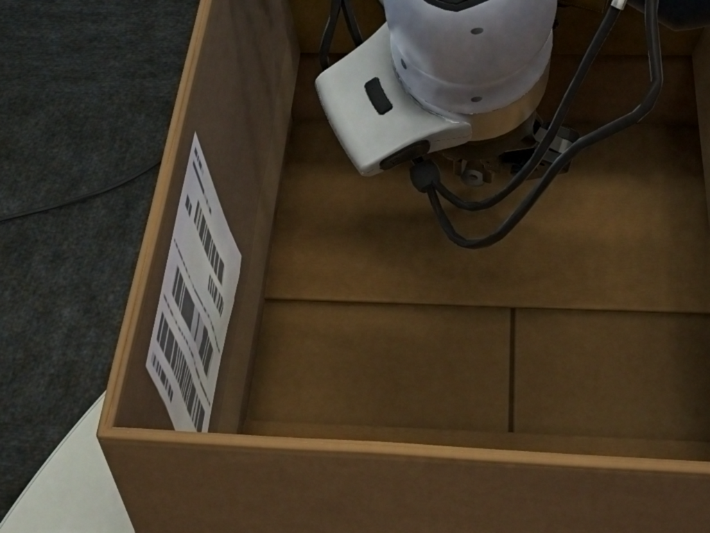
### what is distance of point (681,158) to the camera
40.3 in

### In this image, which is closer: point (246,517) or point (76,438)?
point (246,517)

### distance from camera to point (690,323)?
36.8 in

